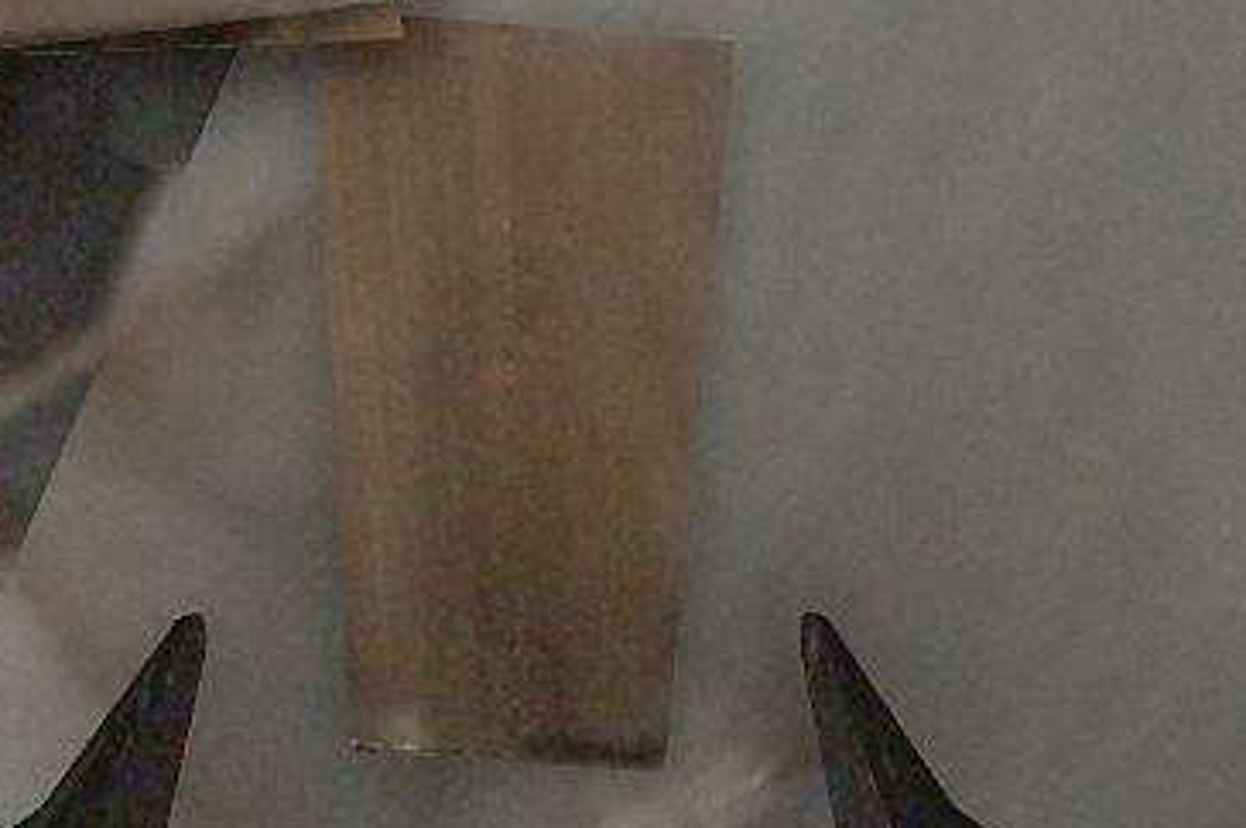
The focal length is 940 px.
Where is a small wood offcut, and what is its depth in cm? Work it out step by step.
Location: (528, 395)
Endpoints: (474, 759), (527, 26)
Size in pixels = sqrt((527 - 474)^2 + (759 - 26)^2) = 735 px
Real size ≈ 11.5 cm
Depth = focal length * real size / size in pixels = 940 * 11.5 / 735 = 14.7 cm
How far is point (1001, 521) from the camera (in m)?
0.148
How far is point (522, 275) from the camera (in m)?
0.138
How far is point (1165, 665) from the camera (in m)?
0.153
